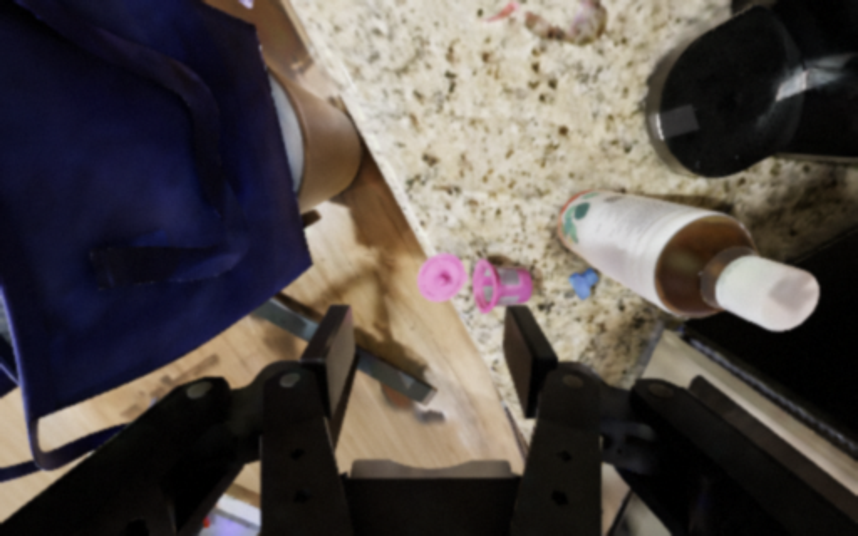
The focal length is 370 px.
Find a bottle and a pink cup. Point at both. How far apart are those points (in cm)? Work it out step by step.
Bottle: at (609, 226), depth ≈ 27.2 cm
Pink cup: at (511, 280), depth ≈ 34.4 cm
Offset in the image plane ≈ 6.9 cm
Depth offset = 34.4 - 27.2 = 7.2 cm
Total distance = sqrt(offset in the image plane^2 + depth offset^2) = sqrt(6.9^2 + 7.2^2) = 10.0 cm
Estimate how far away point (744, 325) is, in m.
0.34
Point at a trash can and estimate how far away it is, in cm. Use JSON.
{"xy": [325, 156], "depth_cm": 66.8}
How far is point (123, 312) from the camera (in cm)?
26.4
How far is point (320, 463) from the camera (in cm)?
6.4
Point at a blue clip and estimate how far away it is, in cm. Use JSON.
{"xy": [584, 278], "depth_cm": 37.4}
